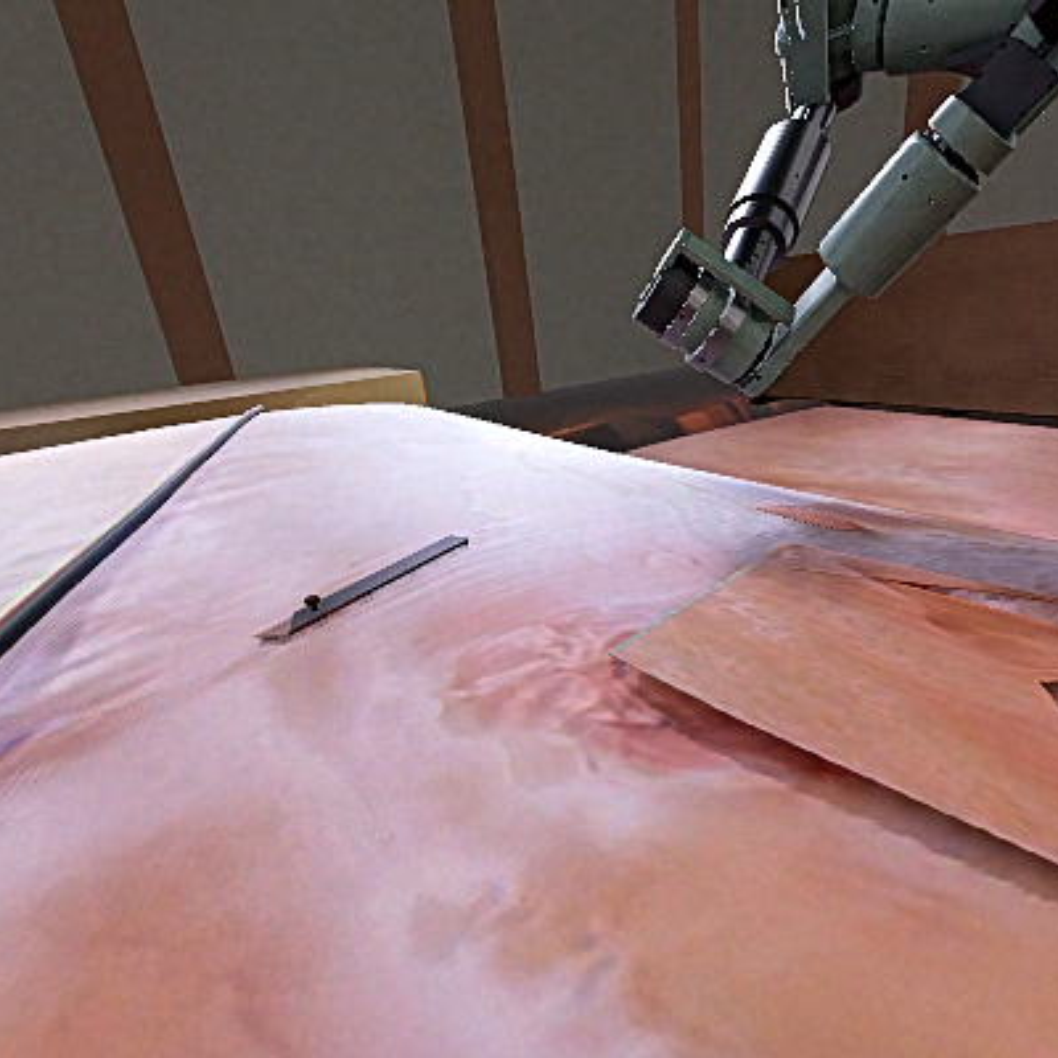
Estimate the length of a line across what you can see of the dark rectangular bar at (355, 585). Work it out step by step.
Physical size ≈ 16.3 cm
Edge pixels: (259, 637), (454, 534)
Apparent size = √((454 − 259)² + (637 − 534)²) = 221 px
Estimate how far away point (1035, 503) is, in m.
1.571
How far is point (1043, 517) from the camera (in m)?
1.492
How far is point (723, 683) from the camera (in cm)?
26.1
